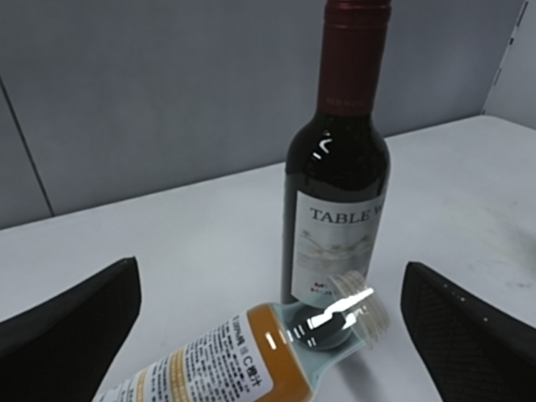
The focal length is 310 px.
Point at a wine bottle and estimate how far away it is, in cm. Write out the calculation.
Position in the image: (323, 213)
Edges: (286, 157), (391, 161)
Apparent size = √((391 - 286)² + (161 - 157)²) = 105 px
Physical size ≈ 5.7 cm
Distance = focal length · physical size / apparent size = 310 · 5.7 / 105 = 16.8 cm
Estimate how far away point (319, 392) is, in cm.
21.2
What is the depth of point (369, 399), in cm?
20.8
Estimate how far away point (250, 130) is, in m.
0.433
